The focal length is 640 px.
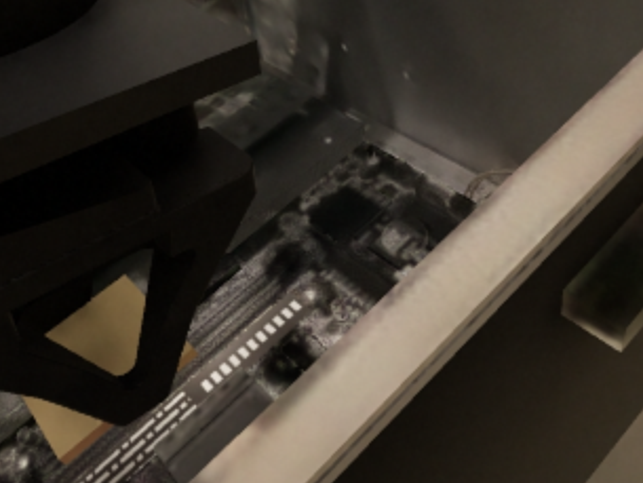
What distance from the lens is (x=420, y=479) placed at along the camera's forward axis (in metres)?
0.106

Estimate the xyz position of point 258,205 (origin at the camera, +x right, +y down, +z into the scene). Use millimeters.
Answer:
(-31, -18, 327)

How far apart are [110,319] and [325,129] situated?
19.2cm

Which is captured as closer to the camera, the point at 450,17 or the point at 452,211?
the point at 450,17

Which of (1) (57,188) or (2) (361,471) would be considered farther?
(1) (57,188)

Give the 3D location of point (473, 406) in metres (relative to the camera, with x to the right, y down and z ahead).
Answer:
(0.025, 0.027, 0.106)

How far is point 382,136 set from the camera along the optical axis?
345 millimetres

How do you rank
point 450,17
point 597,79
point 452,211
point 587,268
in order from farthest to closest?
point 452,211 → point 450,17 → point 597,79 → point 587,268

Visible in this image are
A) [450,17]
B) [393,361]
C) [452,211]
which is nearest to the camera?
[393,361]

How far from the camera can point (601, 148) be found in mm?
99

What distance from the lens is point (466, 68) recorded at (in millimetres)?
262

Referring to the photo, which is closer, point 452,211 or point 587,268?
point 587,268

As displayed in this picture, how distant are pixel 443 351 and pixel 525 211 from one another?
25 millimetres

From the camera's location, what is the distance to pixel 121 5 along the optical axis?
0.368ft

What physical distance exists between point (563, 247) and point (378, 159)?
0.228 m

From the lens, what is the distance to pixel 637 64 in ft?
0.356

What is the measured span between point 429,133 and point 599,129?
0.727 ft

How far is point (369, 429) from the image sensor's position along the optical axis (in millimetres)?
84

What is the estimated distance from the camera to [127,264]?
1.063 ft

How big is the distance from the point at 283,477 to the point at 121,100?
5.5 cm

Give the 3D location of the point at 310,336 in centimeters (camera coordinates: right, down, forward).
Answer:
(-0.4, 3.9, 26.8)

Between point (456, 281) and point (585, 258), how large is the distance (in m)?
0.031

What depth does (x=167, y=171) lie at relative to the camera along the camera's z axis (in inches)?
4.94
